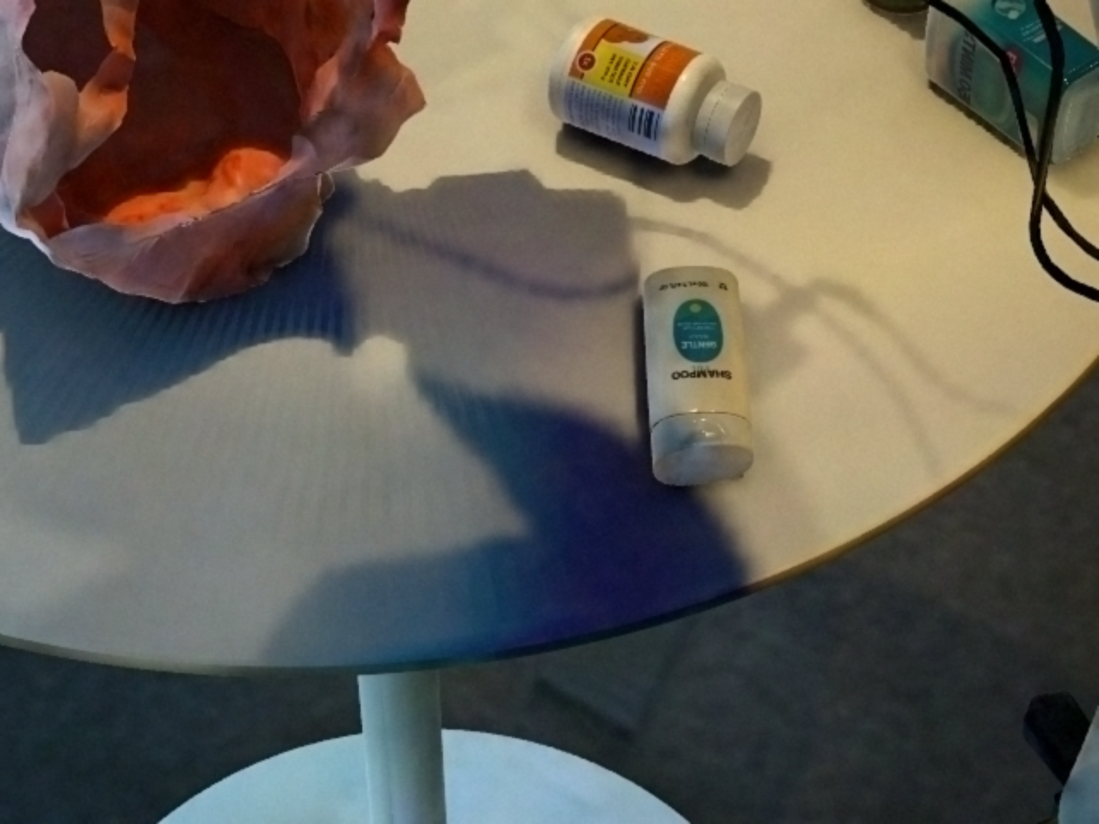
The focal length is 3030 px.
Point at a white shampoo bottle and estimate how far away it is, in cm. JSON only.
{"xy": [691, 340], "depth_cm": 138.2}
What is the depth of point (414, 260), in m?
1.46
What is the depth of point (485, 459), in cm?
137.3
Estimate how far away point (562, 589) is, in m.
1.32
